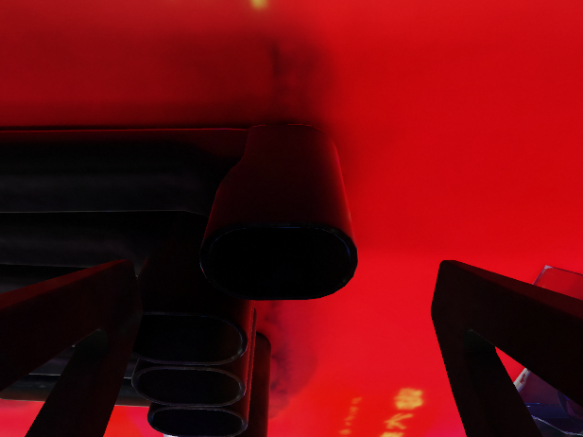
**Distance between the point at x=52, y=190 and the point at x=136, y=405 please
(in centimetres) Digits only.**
12.5

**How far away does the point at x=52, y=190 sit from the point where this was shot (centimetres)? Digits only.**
10.3

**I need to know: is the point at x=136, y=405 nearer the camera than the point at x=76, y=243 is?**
Nope.

